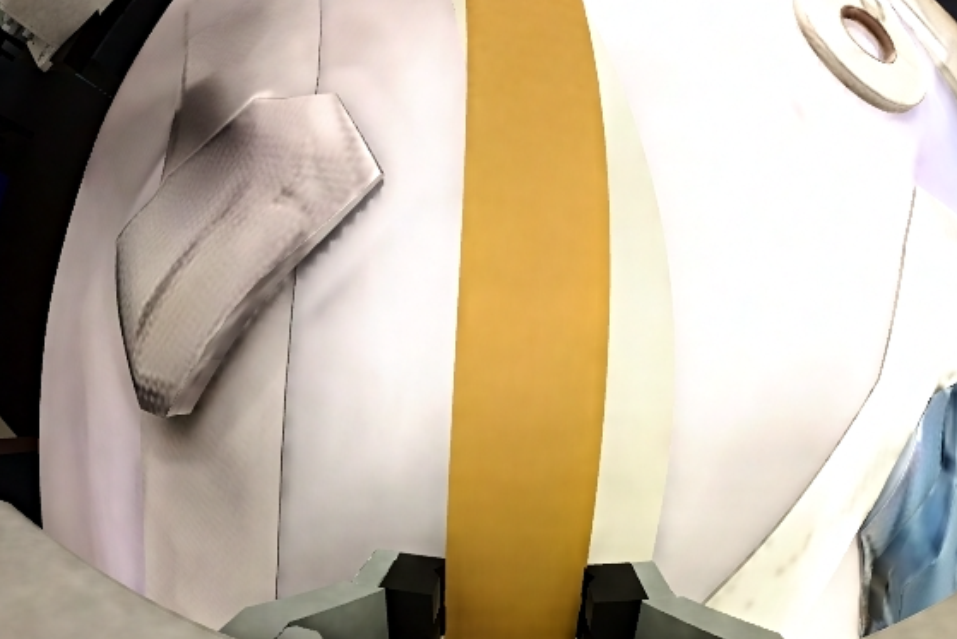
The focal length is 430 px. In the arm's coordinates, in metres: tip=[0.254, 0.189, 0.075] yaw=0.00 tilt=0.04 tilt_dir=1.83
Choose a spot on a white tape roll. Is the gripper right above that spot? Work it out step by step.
White tape roll: at (834, 41)
Going straight down, the gripper lands at: (519, 504)
Offset right in the picture ≈ 0.151 m
Offset up in the picture ≈ 0.204 m
Picture right, in the arm's axes = (cos(yaw), sin(yaw)) = (cos(0.00), sin(0.00)) = (1.000, 0.000)
Picture up, in the arm's axes = (-sin(yaw), cos(yaw)) = (0.000, 1.000)
Move = offset right · picture right + offset up · picture up = 0.151 · (1.000, 0.000) + 0.204 · (0.000, 1.000) = (0.151, 0.204) m
New position = tip + move = (0.254, 0.189) + (0.151, 0.204) = (0.405, 0.393) m
Length of the move = √(0.151² + 0.204²) = 0.254 m
Lined up (within 0.02 m)? 0.254 ≥ 0.02, so no
